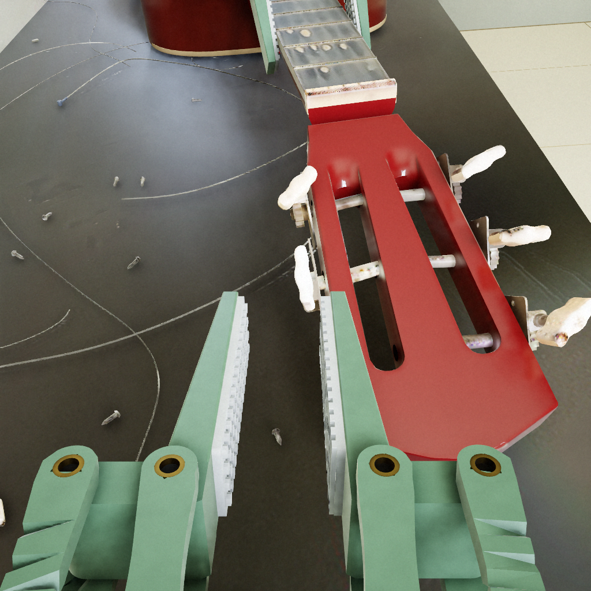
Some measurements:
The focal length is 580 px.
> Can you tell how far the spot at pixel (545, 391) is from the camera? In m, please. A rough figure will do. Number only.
0.22
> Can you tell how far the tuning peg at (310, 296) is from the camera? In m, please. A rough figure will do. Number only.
0.22
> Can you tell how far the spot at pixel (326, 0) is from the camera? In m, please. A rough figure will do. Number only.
0.41
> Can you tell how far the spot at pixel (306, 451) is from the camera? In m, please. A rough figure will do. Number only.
0.26
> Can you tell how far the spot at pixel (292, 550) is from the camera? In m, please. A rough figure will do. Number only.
0.22
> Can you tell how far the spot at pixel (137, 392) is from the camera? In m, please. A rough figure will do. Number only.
0.29
